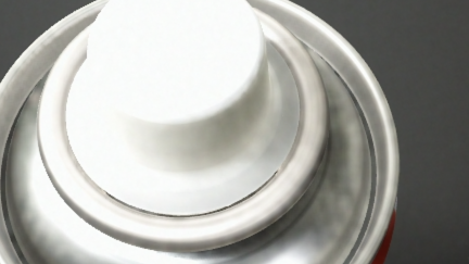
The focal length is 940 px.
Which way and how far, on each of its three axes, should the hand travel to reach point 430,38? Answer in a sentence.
You'd move 7.1 cm to the right, 1.0 cm up and 16.1 cm forward.
